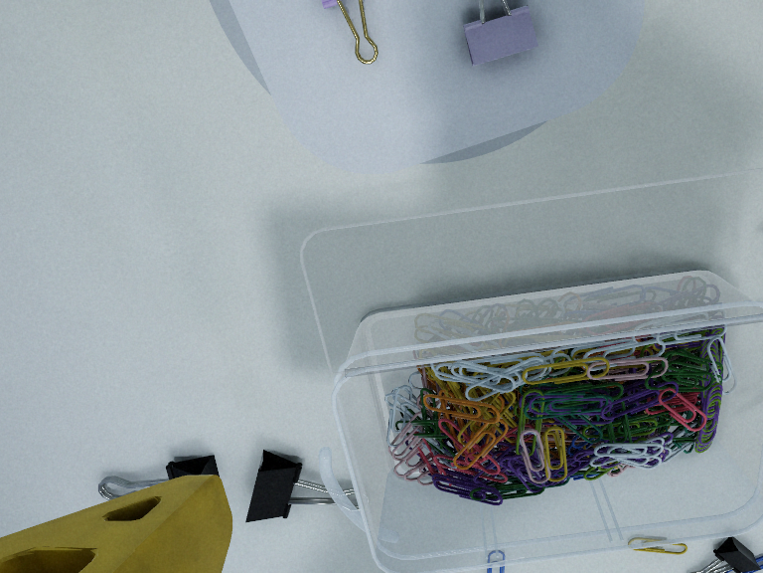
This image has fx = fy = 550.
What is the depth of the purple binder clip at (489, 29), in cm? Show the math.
True size ≈ 2.0 cm
Edges: (465, 36), (531, 19)
Size in pixels = sqrt((531 - 465)^2 + (36 - 19)^2) = 68 px
Depth = focal length * true size / size in pixels = 550 * 2.0 / 68 = 16.2 cm
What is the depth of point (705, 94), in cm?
17.6
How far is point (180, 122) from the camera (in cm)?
17.2
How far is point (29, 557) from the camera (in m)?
0.067
